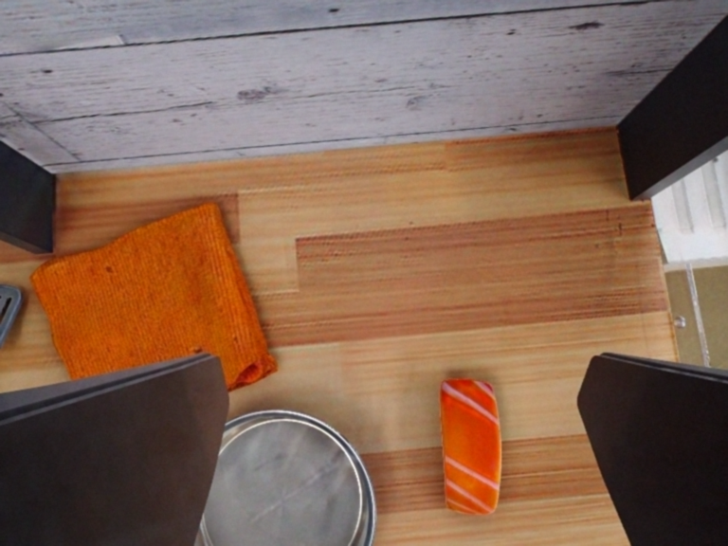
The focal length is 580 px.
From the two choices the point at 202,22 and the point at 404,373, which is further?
the point at 404,373

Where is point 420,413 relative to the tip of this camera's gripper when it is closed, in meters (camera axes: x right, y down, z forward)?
(0.024, 0.059, 0.220)

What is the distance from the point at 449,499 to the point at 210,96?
0.735ft

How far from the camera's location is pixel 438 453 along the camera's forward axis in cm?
30.9

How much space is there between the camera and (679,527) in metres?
0.066

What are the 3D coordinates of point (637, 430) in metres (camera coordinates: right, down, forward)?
(0.035, 0.020, 0.075)

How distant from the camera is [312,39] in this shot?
226 millimetres

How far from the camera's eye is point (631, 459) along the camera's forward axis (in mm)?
77

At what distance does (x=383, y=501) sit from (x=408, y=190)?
0.559 feet

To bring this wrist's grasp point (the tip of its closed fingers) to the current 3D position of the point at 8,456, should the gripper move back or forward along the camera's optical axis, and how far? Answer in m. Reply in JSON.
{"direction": "back", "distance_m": 0.054}

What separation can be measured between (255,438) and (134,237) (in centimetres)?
12.8

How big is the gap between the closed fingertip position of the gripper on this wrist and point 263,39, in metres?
0.174

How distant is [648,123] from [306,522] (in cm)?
27.4

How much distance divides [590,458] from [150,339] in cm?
24.2

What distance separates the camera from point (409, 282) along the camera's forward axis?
0.325 m

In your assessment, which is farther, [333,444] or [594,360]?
[333,444]

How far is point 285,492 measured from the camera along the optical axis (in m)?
0.306

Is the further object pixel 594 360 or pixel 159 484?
pixel 594 360

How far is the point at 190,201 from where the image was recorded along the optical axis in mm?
334

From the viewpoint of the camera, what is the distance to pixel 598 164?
335 millimetres

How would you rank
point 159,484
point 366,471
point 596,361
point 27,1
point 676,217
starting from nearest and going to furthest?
point 159,484 < point 596,361 < point 27,1 < point 366,471 < point 676,217

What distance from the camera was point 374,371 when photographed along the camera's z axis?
0.317m

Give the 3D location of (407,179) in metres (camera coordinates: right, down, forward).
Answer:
(0.025, -0.054, 0.335)

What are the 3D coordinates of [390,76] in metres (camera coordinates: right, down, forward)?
(0.012, -0.088, 0.259)

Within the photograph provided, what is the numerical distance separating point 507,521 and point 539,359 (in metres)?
0.086

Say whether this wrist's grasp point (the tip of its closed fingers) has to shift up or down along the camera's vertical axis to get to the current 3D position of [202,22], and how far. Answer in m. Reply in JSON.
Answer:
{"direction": "up", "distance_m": 0.106}

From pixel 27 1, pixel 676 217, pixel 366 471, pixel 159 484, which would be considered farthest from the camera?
pixel 676 217
